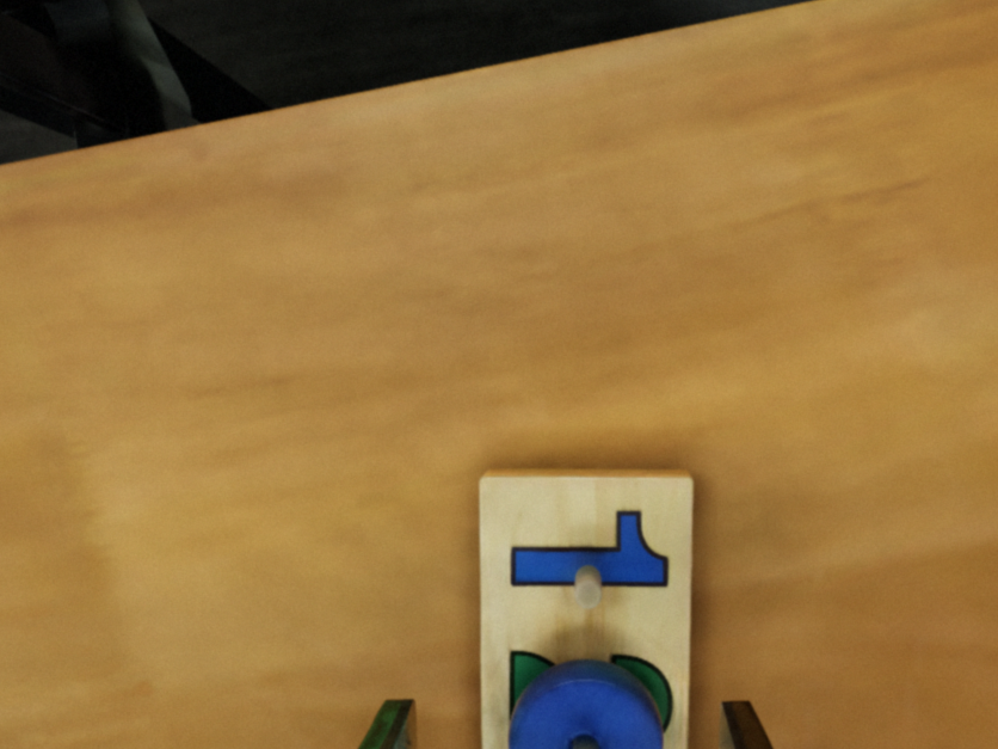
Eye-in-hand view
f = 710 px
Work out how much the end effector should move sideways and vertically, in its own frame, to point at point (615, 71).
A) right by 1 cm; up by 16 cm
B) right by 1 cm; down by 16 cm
A
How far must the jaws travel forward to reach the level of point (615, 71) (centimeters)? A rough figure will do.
2 cm
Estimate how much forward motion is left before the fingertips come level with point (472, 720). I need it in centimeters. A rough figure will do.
2 cm
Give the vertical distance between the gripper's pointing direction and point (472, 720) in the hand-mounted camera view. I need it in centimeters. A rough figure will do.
down by 1 cm
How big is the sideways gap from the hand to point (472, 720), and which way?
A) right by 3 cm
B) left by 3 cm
B
